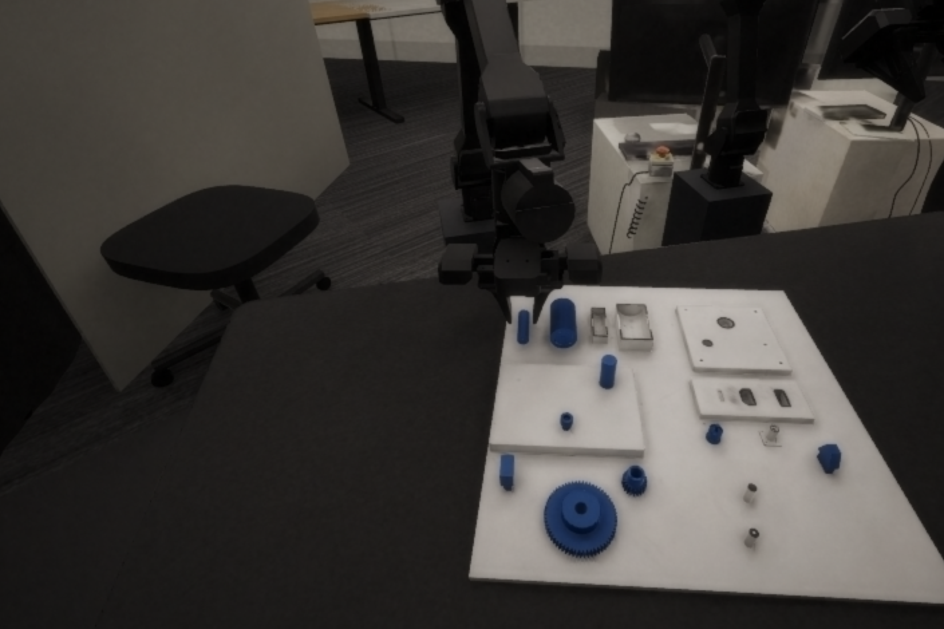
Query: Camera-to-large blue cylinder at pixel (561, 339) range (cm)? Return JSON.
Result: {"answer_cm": 57.6}
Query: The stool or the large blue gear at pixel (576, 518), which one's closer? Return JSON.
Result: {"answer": "large blue gear"}
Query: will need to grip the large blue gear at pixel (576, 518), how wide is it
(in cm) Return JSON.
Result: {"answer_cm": 6.2}
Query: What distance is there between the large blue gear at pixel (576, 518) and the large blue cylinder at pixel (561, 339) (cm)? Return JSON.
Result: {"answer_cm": 21.7}
